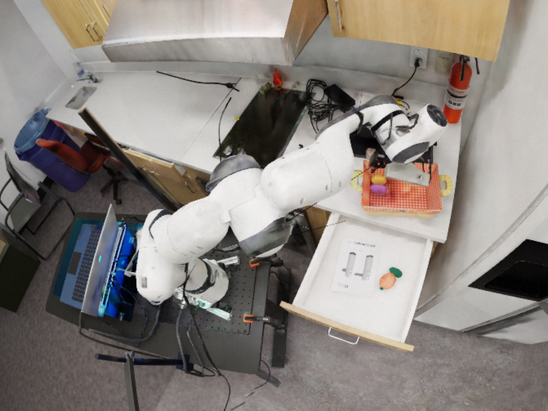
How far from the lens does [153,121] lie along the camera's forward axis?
1539mm

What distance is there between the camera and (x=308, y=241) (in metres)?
1.467

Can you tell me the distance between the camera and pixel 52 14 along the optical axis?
112.4 cm

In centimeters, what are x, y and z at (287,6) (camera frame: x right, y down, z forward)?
(2.7, -40.4, 50.8)

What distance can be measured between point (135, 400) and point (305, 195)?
27.79 inches

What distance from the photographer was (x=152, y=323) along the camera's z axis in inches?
42.06

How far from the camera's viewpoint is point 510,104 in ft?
1.892

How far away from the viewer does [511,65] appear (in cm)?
56.6

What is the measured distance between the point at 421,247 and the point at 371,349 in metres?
0.819

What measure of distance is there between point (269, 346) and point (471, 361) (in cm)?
120.6

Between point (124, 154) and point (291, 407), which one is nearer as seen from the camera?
point (124, 154)

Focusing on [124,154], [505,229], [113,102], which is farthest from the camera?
[113,102]

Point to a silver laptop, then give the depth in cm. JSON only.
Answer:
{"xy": [94, 274], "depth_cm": 89.1}

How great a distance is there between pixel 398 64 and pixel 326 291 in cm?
94.8

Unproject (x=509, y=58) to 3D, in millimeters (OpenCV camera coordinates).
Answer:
(679, -397, 584)

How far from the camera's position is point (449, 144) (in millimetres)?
1020

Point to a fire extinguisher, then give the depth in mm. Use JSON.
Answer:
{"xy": [454, 96], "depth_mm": 929}

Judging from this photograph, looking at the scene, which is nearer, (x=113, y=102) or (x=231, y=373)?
(x=231, y=373)

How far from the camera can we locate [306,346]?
161.2 centimetres
